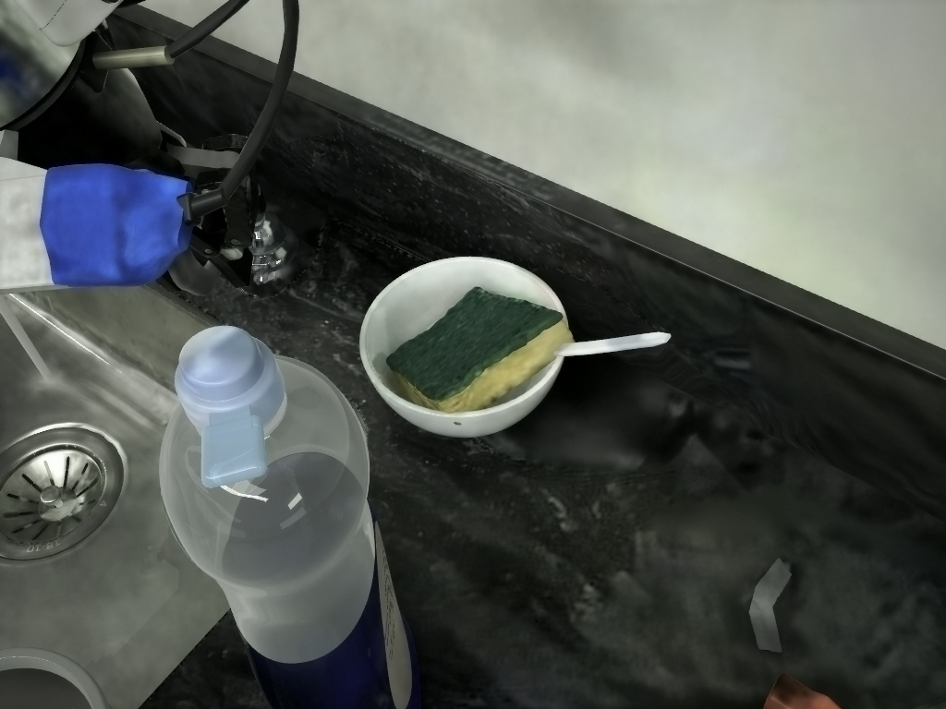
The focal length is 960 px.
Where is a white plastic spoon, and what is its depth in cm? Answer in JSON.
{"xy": [578, 346], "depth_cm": 51.6}
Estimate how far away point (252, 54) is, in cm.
63.5
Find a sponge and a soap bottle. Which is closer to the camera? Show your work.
Sponge: pixel (460, 350), depth ~ 53.3 cm
Soap bottle: pixel (239, 442), depth ~ 24.1 cm
Comparison: 24.1 < 53.3
Answer: soap bottle
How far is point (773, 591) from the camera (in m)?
0.49
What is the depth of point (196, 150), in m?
0.43
